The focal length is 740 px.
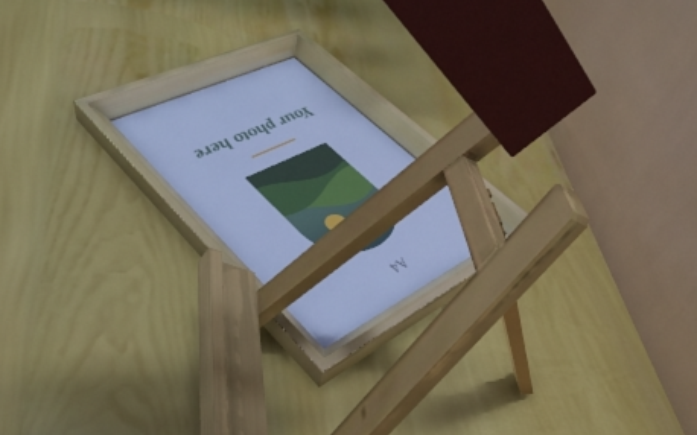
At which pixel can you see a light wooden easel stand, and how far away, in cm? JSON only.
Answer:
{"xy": [227, 292], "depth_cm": 45.1}

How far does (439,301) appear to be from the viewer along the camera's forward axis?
1.721 feet

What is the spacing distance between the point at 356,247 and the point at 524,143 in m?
0.24

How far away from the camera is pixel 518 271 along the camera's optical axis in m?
0.28

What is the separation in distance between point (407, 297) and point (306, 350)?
0.309 ft

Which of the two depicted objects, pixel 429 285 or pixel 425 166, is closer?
pixel 425 166

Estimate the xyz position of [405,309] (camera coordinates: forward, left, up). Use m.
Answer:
(0.504, -0.039, -0.063)

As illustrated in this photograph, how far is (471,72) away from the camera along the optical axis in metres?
0.14

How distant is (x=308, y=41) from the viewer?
0.71m

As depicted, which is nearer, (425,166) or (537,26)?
(537,26)

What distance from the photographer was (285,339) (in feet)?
1.58

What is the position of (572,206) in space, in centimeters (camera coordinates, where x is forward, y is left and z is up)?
(27.6, -8.4, 0.4)

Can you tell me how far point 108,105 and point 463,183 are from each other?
38.3 cm

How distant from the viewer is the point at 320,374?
463mm

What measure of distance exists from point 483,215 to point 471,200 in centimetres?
1.3

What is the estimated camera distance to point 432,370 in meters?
0.31

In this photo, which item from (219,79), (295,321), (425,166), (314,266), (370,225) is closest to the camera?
(425,166)

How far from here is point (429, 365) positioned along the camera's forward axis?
1.014 ft
